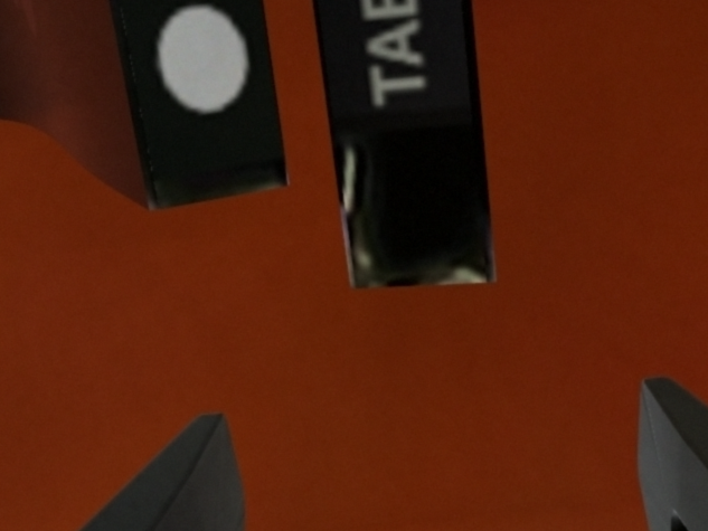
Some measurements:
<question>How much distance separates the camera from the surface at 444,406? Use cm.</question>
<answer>approx. 32.7 cm</answer>
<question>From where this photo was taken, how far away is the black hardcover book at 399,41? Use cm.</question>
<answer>approx. 11.8 cm</answer>
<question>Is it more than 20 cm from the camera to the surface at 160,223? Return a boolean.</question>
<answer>true</answer>
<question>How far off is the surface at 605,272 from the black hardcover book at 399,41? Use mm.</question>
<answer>approx. 210 mm</answer>
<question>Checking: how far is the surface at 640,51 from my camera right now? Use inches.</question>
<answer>approx. 11.6 in</answer>
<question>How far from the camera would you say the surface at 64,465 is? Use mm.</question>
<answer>approx. 337 mm</answer>
